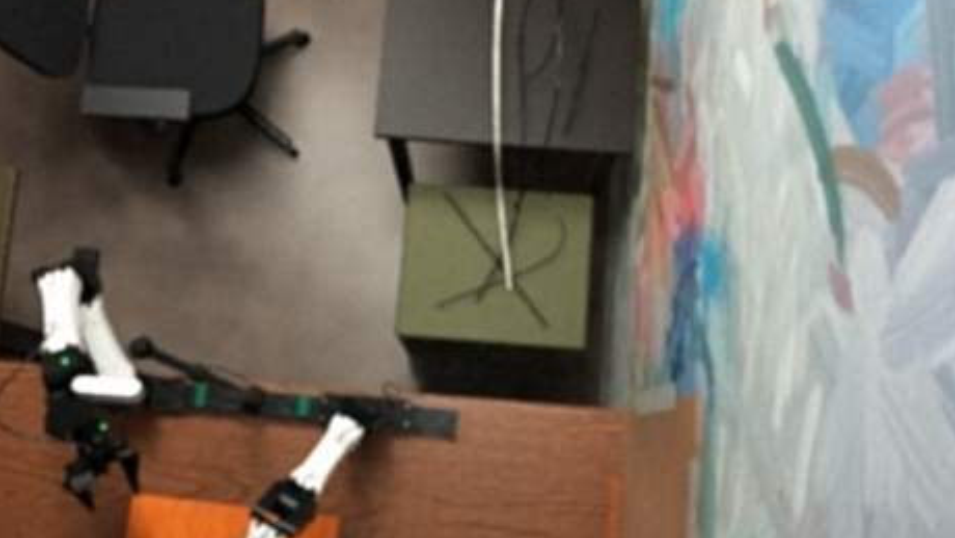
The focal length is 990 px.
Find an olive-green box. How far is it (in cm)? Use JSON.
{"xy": [472, 333], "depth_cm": 246.3}
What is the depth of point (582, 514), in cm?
214.6
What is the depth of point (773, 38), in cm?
132.9
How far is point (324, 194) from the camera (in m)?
3.05
